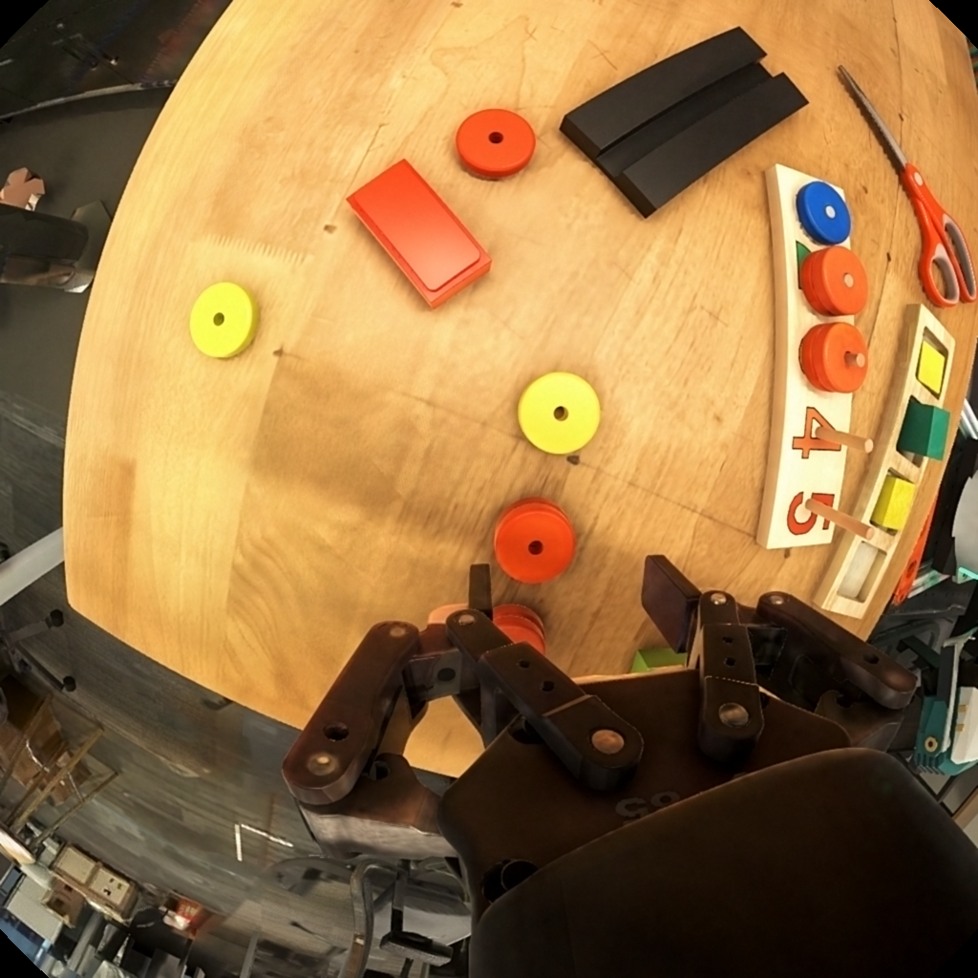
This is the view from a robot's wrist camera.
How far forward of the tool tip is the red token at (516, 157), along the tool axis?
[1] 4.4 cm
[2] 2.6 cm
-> [1]
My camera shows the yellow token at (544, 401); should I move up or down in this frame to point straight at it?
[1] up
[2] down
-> [1]
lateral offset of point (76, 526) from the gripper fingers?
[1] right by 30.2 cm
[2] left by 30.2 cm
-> [2]
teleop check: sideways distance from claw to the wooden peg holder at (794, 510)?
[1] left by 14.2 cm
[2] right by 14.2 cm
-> [2]
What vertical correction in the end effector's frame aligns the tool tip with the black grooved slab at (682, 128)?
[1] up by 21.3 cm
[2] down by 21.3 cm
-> [1]
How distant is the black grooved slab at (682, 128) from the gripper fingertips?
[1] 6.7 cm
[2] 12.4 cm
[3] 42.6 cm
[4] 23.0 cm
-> [4]
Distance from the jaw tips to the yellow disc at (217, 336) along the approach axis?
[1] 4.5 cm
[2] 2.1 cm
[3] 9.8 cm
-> [1]
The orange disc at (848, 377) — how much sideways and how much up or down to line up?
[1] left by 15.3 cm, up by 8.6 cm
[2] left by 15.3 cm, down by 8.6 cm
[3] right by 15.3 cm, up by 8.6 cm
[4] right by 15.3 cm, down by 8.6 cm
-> [3]
